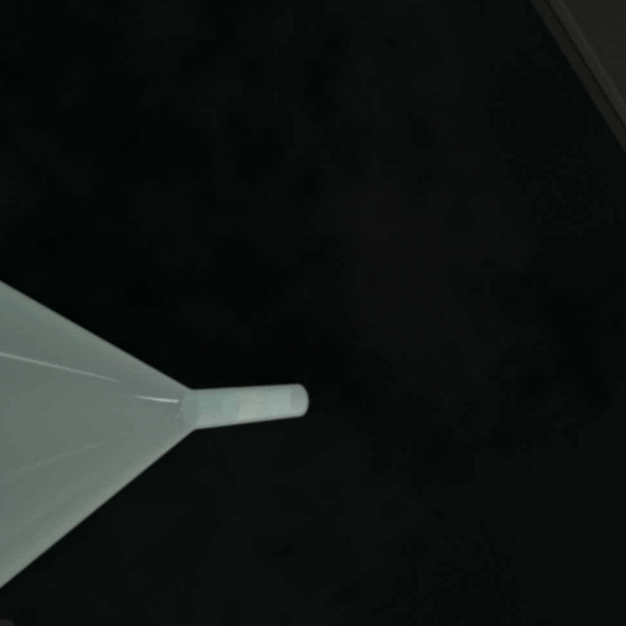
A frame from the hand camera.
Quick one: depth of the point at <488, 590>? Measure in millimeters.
263
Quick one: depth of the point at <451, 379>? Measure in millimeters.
248
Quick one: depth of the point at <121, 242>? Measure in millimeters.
204
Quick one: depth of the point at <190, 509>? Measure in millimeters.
219
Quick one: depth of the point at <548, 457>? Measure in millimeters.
267
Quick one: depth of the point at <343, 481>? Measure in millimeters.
237
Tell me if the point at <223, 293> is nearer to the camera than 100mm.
no
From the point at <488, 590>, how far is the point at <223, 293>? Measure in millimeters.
155
